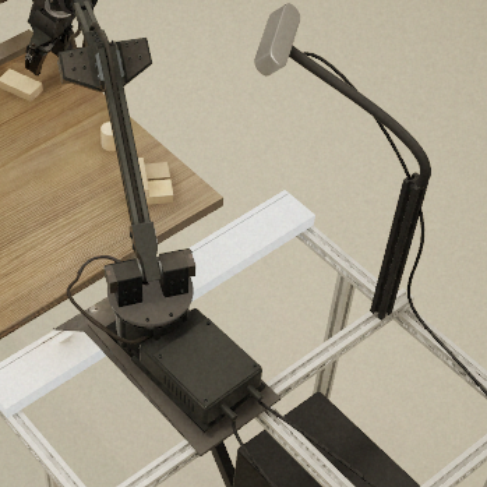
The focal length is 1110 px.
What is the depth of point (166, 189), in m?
1.486
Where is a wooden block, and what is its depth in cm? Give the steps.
Pixel: (31, 91)
Opposite edges: (0, 76), (38, 93)
Size in the image = sqrt((38 - 0)**2 + (93 - 76)**2) = 42 px
Actual size ~ 6.3 cm
Distance from the camera = focal length * actual size / size in the image = 1110 * 6.3 / 42 = 166.5 cm
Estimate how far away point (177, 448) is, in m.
1.270
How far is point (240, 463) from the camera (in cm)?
155.1
